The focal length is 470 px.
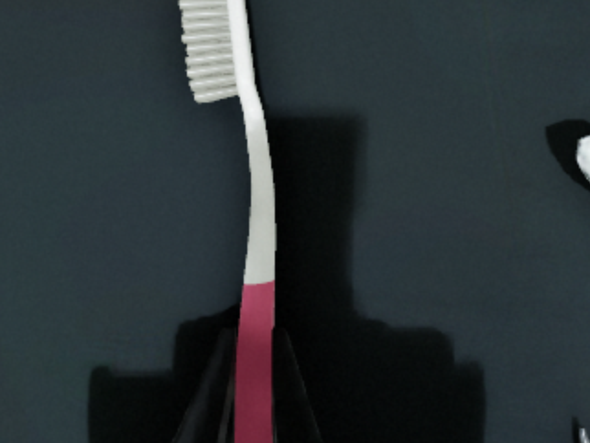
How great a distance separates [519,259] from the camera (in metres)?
0.129

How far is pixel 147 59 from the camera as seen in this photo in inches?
4.58

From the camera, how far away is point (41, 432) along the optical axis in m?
0.125

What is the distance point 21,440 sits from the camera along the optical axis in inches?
4.90

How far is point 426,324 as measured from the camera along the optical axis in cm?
12.9

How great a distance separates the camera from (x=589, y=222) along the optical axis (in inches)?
5.10

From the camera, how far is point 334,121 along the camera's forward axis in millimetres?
122

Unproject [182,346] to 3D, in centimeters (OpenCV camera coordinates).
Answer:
(-3.1, 3.3, 12.5)

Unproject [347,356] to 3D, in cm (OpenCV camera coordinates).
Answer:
(1.3, 3.6, 12.9)

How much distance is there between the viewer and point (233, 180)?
121 millimetres

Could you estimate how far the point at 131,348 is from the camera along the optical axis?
0.124 metres

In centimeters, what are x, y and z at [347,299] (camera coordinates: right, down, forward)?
(1.3, 2.0, 12.7)
